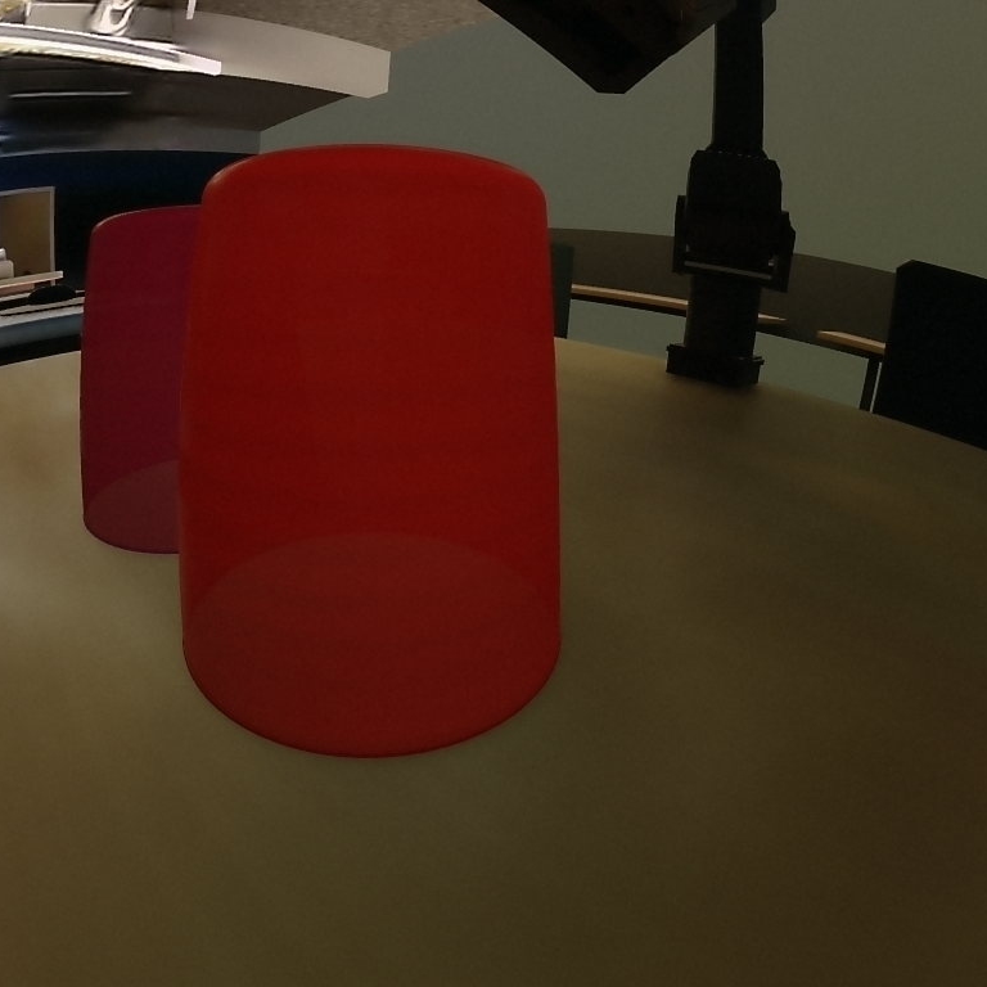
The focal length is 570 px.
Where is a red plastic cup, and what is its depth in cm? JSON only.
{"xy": [424, 589], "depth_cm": 7.3}
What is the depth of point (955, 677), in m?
0.092
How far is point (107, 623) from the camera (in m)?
0.102
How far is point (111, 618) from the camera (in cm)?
10.3
